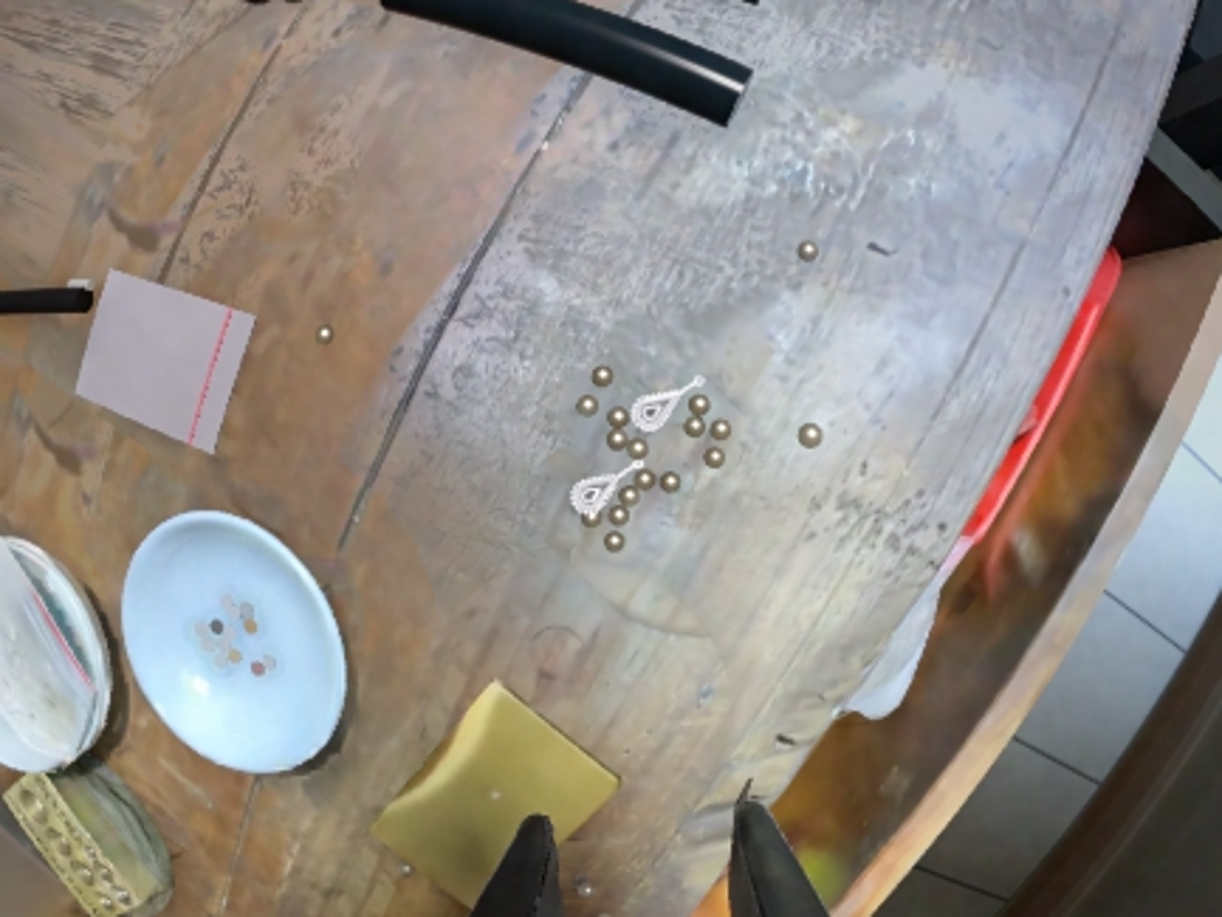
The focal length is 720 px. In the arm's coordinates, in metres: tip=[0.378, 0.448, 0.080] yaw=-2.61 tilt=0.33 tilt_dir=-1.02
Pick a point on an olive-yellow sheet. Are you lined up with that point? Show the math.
Olive-yellow sheet: pixel (534, 774)
Going straight down, the gripper lands at: (650, 587)
Error right in the picture ≈ -0.041 m
Error up in the picture ≈ -0.066 m
Picture right, in the arm's axes = (cos(yaw), sin(yaw)) = (cos(-2.61), sin(-2.61)) = (-0.862, -0.507)
Picture up, in the arm's axes = (-sin(yaw), cos(yaw)) = (0.507, -0.862)
Move = error right × picture right + error up × picture up = -0.041 × (-0.862, -0.507) + (-0.066) × (0.507, -0.862) = (0.002, 0.078) m
Target = tip + move = (0.378, 0.448) + (0.002, 0.078) = (0.380, 0.526) m
Distance to move = √(0.002² + 0.078²) = 0.078 m
Lined up (within 0.02 m)? 0.078 ≥ 0.02, so no
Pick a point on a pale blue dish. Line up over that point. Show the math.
Pale blue dish: pixel (182, 593)
Going straight down, the gripper lands at: (650, 587)
Error right in the picture ≈ -0.165 m
Error up in the picture ≈ 0.001 m
Picture right, in the arm's axes = (cos(yaw), sin(yaw)) = (cos(-2.61), sin(-2.61)) = (-0.862, -0.507)
Picture up, in the arm's axes = (-sin(yaw), cos(yaw)) = (0.507, -0.862)
Move = error right × picture right + error up × picture up = -0.165 × (-0.862, -0.507) + 0.001 × (0.507, -0.862) = (0.143, 0.083) m
Target = tip + move = (0.378, 0.448) + (0.143, 0.083) = (0.521, 0.531) m
Distance to move = √(0.143² + 0.083²) = 0.165 m
Lined up before moving (within 0.02 m)? 0.165 ≥ 0.02, so no
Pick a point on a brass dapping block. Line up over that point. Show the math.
Brass dapping block: pixel (55, 816)
Going straight down, the gripper lands at: (650, 587)
Error right in the picture ≈ -0.272 m
Error up in the picture ≈ -0.105 m
Picture right, in the arm's axes = (cos(yaw), sin(yaw)) = (cos(-2.61), sin(-2.61)) = (-0.862, -0.507)
Picture up, in the arm's axes = (-sin(yaw), cos(yaw)) = (0.507, -0.862)
Move = error right × picture right + error up × picture up = -0.272 × (-0.862, -0.507) + (-0.105) × (0.507, -0.862) = (0.181, 0.228) m
Target = tip + move = (0.378, 0.448) + (0.181, 0.228) = (0.559, 0.676) m
Distance to move = √(0.181² + 0.228²) = 0.291 m
Lined up before moving (within 0.02 m)? 0.291 ≥ 0.02, so no
